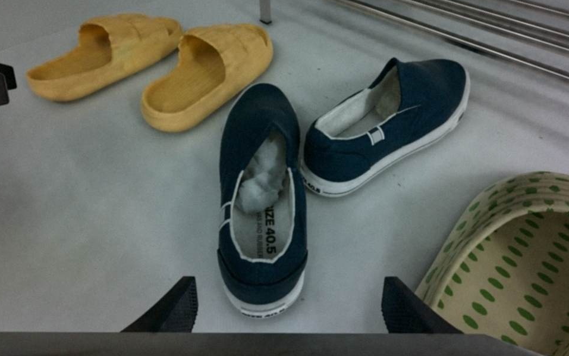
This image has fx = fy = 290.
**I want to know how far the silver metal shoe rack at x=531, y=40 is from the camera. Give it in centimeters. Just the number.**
35.2

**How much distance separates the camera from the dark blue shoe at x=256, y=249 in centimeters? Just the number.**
24.7

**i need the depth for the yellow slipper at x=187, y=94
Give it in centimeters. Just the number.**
38.5

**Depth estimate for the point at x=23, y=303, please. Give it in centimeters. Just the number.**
24.2

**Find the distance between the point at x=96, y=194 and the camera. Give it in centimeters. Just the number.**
31.0

